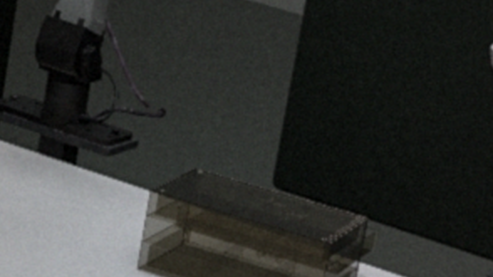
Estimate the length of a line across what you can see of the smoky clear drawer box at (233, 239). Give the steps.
Actual size ≈ 26.9 cm
Opposite edges: (146, 214), (357, 275)
Apparent size = √((357 − 146)² + (275 − 214)²) = 220 px
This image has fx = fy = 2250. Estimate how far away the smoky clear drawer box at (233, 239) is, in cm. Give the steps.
Distance from the camera = focal length × actual size / apparent size = 2250 × 26.9 / 220 = 275.1 cm
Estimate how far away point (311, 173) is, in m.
3.589
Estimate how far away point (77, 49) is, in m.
3.148
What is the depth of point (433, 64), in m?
3.471
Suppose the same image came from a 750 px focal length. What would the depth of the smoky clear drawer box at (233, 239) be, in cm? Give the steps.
Distance from the camera = focal length × actual size / apparent size = 750 × 26.9 / 220 = 91.7 cm
